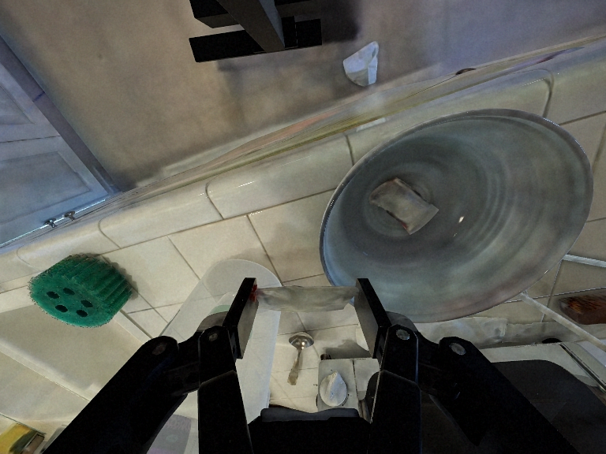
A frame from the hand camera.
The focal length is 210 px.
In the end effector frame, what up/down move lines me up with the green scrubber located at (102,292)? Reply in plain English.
According to the wrist camera, the green scrubber sits relative to the claw's center line at 0.10 m down.
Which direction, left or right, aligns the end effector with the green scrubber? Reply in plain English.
To bring the tool in line with the green scrubber, nudge it left.
